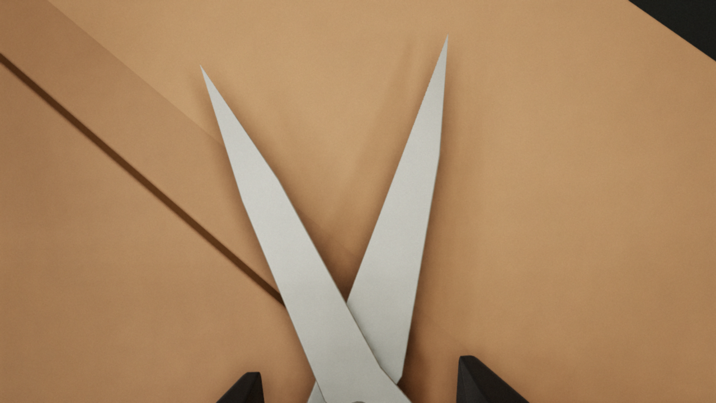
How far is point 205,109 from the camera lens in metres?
0.141

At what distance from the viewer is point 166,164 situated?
136 mm

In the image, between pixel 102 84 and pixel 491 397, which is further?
pixel 102 84

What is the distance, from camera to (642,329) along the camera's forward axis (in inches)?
5.08

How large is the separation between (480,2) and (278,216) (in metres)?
0.080

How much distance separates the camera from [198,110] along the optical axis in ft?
0.461

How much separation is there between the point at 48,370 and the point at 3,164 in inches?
2.05

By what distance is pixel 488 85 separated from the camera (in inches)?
5.52

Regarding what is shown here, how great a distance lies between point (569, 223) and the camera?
134 millimetres

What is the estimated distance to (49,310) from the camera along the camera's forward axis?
0.424 feet

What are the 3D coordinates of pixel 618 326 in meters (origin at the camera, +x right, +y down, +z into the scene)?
(0.062, 0.030, 0.129)

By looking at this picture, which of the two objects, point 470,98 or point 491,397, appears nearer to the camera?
point 491,397

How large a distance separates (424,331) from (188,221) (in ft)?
0.207

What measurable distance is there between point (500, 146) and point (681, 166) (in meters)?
0.045

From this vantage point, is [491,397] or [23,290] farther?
[23,290]

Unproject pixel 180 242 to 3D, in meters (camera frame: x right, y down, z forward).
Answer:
(-0.043, 0.010, 0.132)

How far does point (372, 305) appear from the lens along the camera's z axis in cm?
11.4
